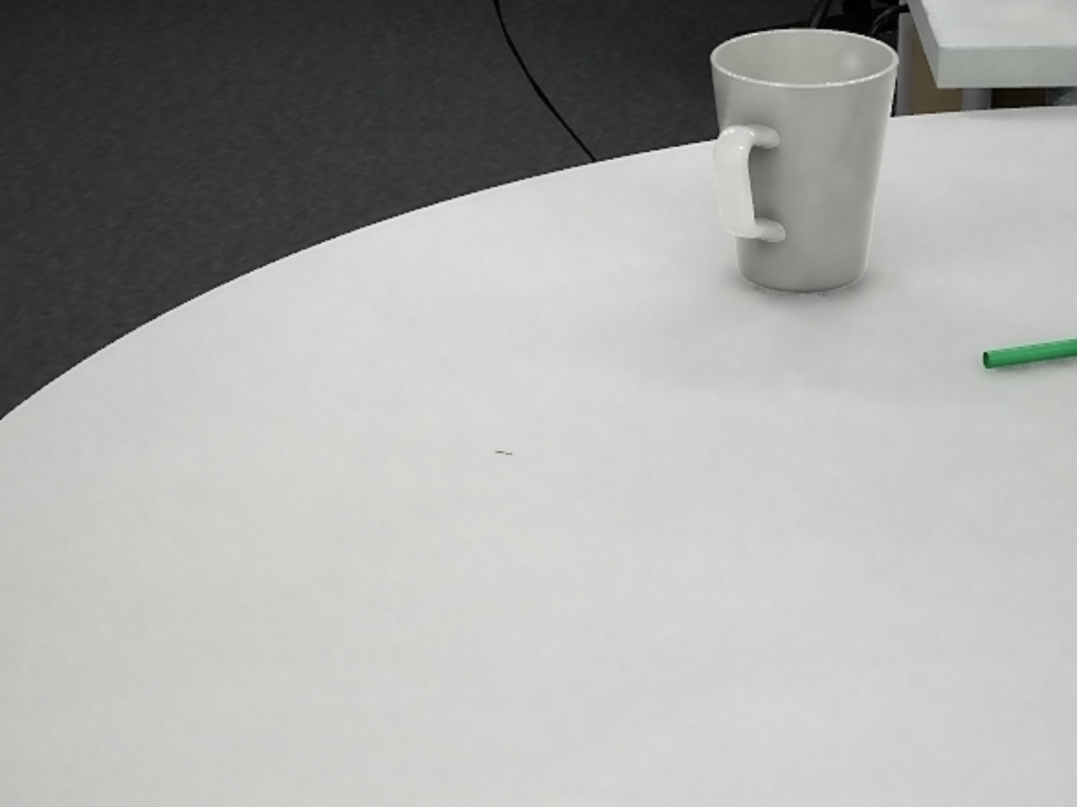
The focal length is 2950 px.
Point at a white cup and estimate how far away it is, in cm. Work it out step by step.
Pixel: (777, 142)
Endpoints: (804, 29), (804, 292)
Apparent size = 292 - 29 = 263 px
Actual size ≈ 13.1 cm
Distance from the camera = focal length · actual size / apparent size = 2950 · 13.1 / 263 = 146.9 cm
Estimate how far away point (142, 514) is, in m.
1.189
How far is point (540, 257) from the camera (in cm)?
144.9
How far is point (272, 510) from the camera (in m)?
1.192
